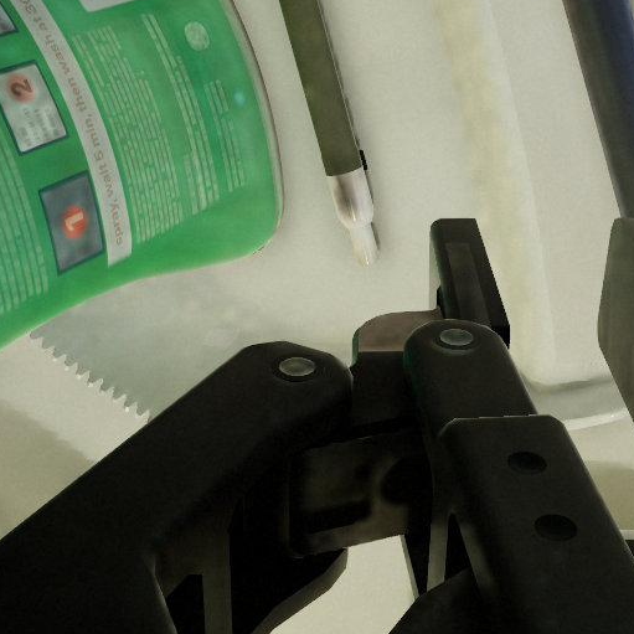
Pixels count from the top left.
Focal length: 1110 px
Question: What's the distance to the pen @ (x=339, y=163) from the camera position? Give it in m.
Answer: About 0.30m

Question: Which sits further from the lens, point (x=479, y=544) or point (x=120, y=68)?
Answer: Point (x=120, y=68)

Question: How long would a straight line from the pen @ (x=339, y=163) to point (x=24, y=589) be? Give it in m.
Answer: About 0.23m

